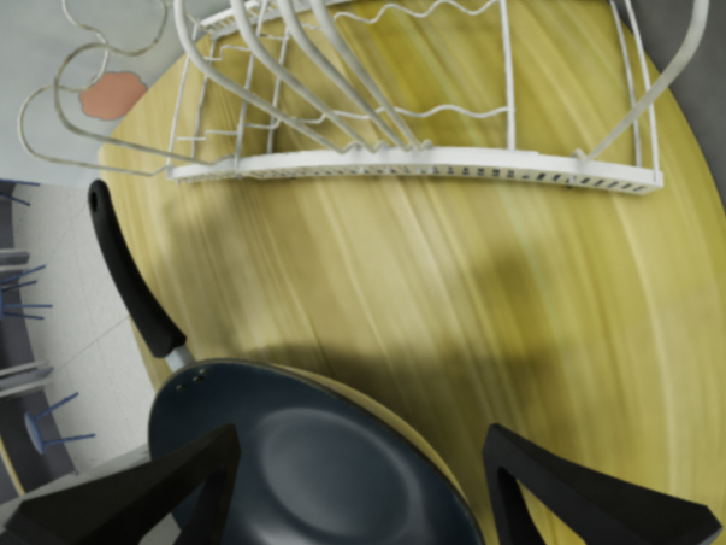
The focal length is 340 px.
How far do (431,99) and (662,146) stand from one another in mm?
184

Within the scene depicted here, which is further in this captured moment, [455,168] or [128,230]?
[128,230]

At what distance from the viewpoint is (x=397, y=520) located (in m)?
0.26

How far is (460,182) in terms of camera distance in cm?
23.1

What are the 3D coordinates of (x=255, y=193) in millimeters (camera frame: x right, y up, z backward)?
(-94, 69, -288)

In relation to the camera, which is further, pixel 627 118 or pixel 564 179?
pixel 564 179

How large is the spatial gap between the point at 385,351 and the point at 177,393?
176 millimetres

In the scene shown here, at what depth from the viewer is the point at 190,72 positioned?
31.3 centimetres

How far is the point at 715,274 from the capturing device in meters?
0.16

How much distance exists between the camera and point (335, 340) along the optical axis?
0.887 ft

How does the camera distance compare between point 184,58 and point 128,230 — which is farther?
point 128,230

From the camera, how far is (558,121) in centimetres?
20.3

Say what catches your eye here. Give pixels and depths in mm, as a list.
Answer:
- white wire rack [331,158]: 221 mm

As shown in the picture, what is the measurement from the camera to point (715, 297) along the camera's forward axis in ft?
0.54

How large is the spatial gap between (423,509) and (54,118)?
596 millimetres

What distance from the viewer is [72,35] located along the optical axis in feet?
0.66

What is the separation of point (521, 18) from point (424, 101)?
114 mm

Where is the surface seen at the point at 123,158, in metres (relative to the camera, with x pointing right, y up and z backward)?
(-0.315, 0.150, -0.360)
